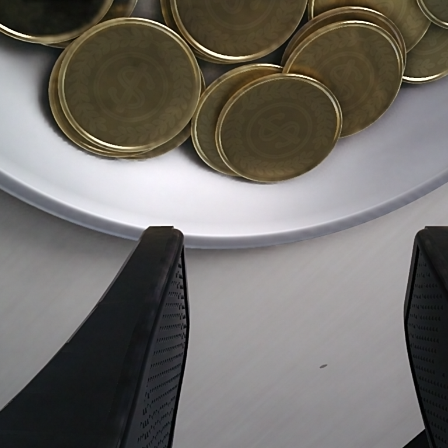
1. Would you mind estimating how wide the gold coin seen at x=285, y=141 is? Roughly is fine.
3 cm.
